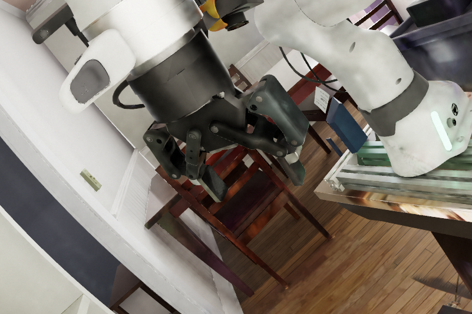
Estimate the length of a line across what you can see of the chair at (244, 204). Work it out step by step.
Physical span ≈ 41.4 cm
Edges: (217, 231), (275, 174)
Span in pixels = √((275 - 217)² + (231 - 174)²) = 81 px
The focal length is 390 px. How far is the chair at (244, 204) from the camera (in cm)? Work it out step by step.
Distance from the camera = focal length · physical span / span in pixels = 390 · 41.4 / 81 = 199.3 cm
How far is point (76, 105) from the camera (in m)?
0.252
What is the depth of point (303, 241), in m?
2.266
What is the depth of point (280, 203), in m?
1.996
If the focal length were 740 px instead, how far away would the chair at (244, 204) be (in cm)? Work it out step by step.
Distance from the camera = focal length · physical span / span in pixels = 740 · 41.4 / 81 = 378.2 cm
